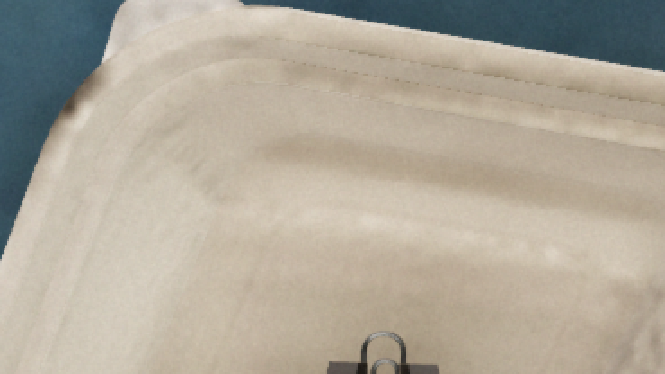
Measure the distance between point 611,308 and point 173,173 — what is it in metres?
0.09

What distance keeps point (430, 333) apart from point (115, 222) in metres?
0.07

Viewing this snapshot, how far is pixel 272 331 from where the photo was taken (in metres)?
0.17

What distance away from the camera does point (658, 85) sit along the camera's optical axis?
11.8 cm

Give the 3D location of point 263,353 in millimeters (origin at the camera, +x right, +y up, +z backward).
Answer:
(-13, -32, -174)

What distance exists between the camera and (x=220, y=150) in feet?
0.51

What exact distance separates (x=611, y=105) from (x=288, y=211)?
0.07 metres

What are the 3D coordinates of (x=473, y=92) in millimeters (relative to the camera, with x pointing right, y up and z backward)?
(20, 13, -124)

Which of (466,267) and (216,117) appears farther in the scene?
(466,267)

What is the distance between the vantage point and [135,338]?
16.4 centimetres

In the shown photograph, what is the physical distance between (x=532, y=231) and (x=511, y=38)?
3.6 centimetres

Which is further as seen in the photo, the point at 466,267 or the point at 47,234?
the point at 466,267

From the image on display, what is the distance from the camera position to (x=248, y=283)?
17.3cm

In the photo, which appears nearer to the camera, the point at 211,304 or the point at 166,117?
the point at 166,117

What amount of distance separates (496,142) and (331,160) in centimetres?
3.8

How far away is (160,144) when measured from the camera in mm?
135

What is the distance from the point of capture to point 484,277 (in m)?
0.17

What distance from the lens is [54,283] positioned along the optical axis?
133 millimetres

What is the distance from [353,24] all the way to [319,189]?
0.06 meters

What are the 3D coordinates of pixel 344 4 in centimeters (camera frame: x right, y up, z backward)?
(0.2, 3.3, -16.5)

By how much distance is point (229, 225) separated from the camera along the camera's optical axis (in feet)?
0.56
